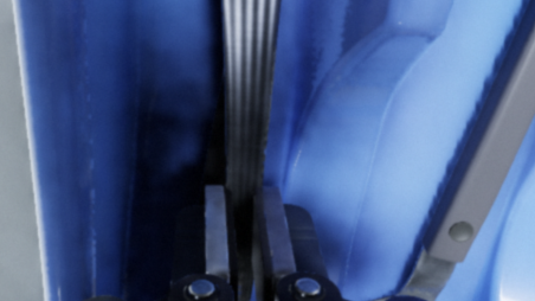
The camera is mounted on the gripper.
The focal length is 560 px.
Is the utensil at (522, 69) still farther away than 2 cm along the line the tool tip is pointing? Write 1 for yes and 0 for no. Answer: 0
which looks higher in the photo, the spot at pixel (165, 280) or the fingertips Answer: The fingertips.
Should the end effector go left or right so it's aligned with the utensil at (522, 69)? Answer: Right.
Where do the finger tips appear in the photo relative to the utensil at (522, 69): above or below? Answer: Below.
